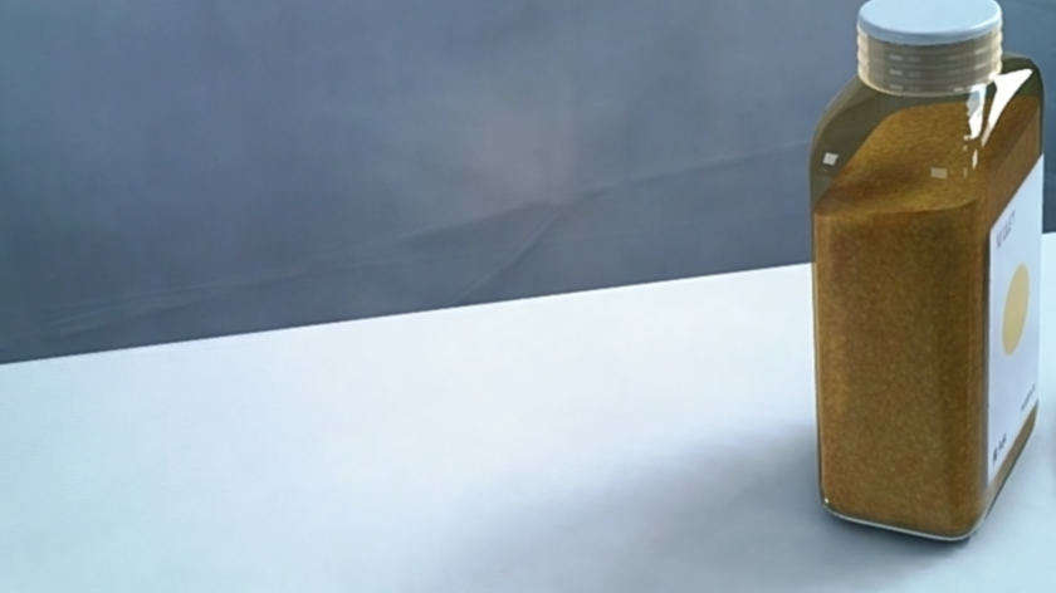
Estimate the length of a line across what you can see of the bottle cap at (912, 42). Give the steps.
Actual span ≈ 4.0 cm
Opposite edges: (857, 42), (1000, 42)
Span in pixels = 1000 − 857 = 143 px
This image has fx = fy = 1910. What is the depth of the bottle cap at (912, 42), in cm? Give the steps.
Depth = focal length × actual span ÷ span in pixels = 1910 × 4.0 ÷ 143 = 53.4 cm
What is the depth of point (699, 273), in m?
1.126
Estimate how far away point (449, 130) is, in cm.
107.4
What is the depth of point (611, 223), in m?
1.108
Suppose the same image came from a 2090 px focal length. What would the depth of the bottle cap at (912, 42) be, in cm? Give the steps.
Depth = focal length × actual span ÷ span in pixels = 2090 × 4.0 ÷ 143 = 58.5 cm
